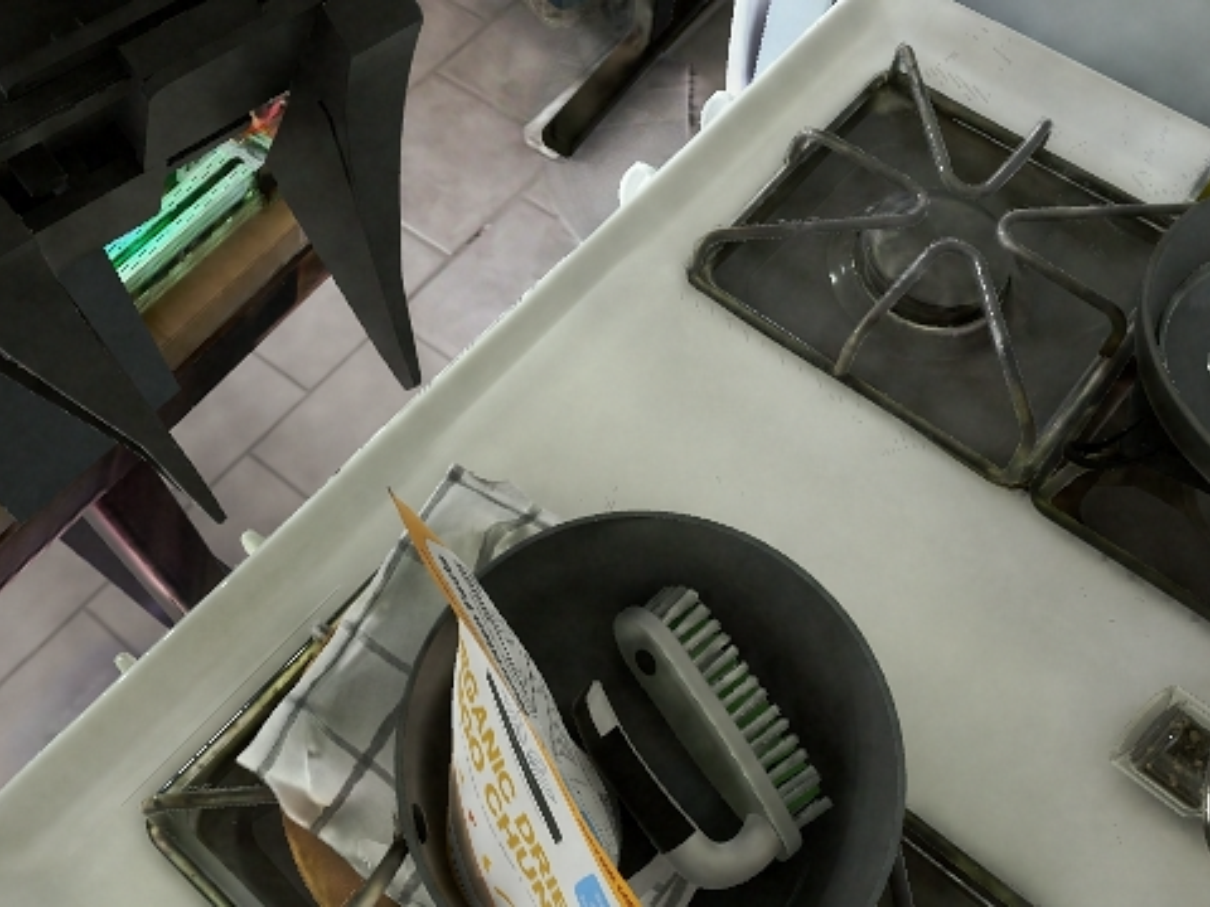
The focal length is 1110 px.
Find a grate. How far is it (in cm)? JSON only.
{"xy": [1012, 371], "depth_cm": 55.0}
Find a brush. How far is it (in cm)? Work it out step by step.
Position in the image: (681, 661)
Edge pixels: (615, 630), (771, 860)
Size in the image = √((771 − 615)² + (860 − 630)²) = 278 px
Physical size ≈ 10.1 cm
Distance = focal length × physical size ÷ size in the image = 1110 × 10.1 ÷ 278 = 40.3 cm
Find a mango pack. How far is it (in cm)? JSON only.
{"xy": [558, 845], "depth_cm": 27.4}
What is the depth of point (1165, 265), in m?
0.541
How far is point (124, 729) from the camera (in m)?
0.496
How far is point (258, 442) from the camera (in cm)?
161.9
